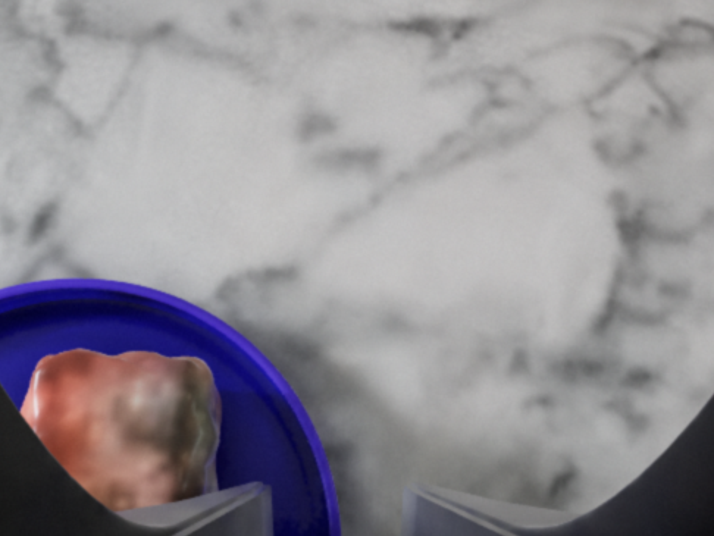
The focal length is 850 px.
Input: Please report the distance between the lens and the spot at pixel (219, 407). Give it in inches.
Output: 5.2 inches
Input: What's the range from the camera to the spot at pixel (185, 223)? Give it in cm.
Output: 15.3 centimetres
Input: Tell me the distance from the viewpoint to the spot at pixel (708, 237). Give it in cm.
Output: 15.6 centimetres
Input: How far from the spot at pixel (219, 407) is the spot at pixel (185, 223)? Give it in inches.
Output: 1.5 inches
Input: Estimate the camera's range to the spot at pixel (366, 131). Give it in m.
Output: 0.160 metres
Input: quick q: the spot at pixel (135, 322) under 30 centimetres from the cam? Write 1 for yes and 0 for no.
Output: 1
